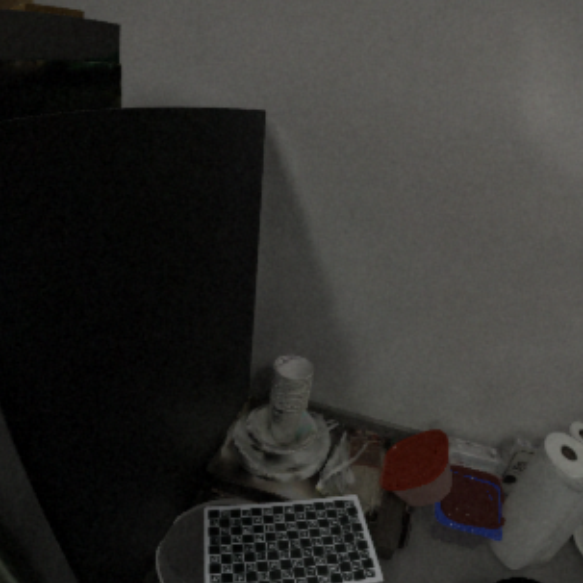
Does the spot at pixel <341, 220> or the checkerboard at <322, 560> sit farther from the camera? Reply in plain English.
I'd go with the spot at pixel <341, 220>.
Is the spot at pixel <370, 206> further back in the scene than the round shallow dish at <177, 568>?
yes
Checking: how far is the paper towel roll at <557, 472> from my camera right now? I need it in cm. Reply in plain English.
Roughly 64.2 cm from the viewpoint.
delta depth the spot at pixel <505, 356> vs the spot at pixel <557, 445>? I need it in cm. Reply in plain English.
Approximately 14.0 cm.
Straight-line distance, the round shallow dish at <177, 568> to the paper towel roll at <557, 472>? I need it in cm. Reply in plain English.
roughly 72.1 cm
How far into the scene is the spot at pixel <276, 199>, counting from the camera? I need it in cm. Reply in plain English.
85.9 cm from the camera.
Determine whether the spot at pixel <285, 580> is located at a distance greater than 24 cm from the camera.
yes
